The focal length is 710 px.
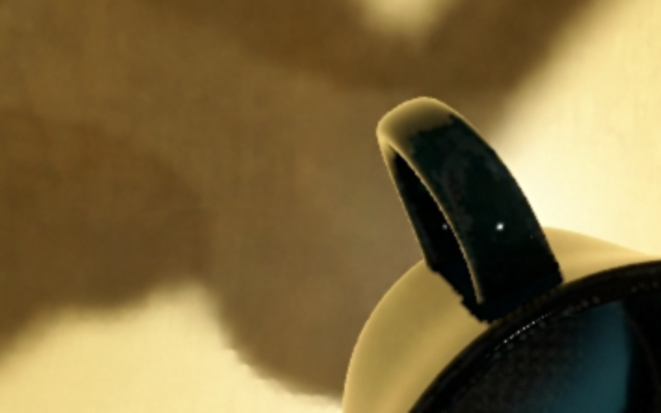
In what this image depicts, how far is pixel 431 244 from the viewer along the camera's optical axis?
0.574ft

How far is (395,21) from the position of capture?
0.935 ft

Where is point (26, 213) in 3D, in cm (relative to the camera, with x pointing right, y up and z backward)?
(-11.6, -0.1, -28.3)

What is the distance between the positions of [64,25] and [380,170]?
0.138 metres

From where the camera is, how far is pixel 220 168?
0.937ft

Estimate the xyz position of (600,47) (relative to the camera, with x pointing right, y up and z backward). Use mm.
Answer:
(116, 68, -290)

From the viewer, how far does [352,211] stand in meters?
0.289

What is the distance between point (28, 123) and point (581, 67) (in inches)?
8.87

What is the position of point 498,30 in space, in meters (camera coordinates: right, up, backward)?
(0.071, 0.074, -0.287)

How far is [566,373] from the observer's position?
0.196 m

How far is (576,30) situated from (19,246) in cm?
24.1

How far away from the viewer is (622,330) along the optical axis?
0.196 m

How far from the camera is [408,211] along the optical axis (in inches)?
6.85

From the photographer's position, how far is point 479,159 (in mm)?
117

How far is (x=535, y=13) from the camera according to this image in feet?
0.944
